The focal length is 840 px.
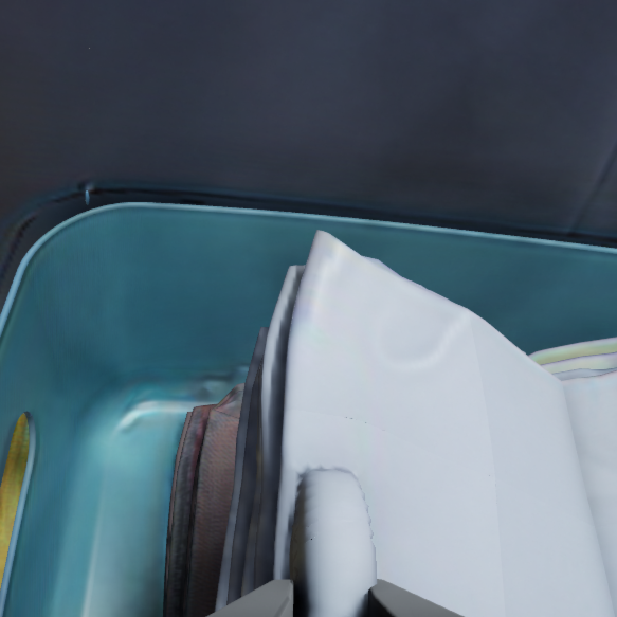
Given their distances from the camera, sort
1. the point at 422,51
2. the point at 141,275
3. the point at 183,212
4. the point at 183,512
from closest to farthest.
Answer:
the point at 422,51 → the point at 183,212 → the point at 141,275 → the point at 183,512

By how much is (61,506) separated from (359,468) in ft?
0.777

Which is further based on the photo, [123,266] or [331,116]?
[123,266]

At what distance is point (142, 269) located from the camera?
0.995 ft

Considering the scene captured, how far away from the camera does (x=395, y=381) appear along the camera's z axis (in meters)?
0.143

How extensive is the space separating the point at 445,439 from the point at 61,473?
0.215 meters

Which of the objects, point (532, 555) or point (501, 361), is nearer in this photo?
point (532, 555)

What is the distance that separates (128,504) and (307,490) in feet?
0.828

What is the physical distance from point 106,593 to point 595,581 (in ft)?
0.693

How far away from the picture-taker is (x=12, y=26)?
234 mm

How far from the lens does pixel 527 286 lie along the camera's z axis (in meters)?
0.318

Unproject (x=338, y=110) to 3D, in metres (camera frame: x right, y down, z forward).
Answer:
(0.009, -0.061, 0.259)

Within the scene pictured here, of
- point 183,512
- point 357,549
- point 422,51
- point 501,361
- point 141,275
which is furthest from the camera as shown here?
point 183,512

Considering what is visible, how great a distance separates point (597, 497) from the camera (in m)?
0.178

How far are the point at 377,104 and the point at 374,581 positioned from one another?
0.184m

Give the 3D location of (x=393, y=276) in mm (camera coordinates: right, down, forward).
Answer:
(16, -6, 161)

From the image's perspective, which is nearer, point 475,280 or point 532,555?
point 532,555

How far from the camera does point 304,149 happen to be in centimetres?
27.2

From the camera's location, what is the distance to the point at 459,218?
0.300m

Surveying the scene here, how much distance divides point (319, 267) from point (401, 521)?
47 millimetres

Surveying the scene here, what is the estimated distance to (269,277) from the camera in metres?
0.312

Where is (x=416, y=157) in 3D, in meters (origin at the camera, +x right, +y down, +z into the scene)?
(0.035, -0.049, 0.274)

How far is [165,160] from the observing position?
0.276 meters
